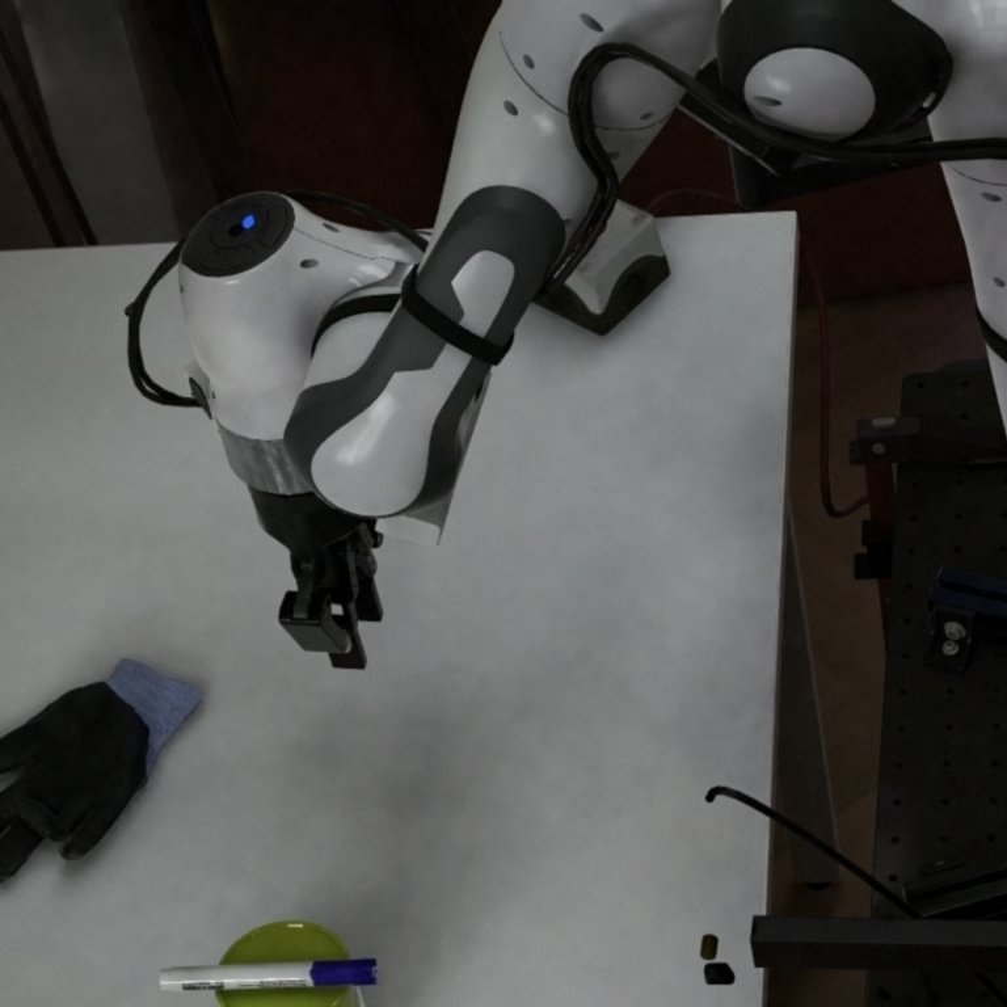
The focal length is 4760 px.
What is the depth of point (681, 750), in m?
3.07
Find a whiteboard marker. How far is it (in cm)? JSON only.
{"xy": [230, 981], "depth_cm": 284.6}
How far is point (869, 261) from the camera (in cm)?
432.7
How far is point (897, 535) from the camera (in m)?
3.12
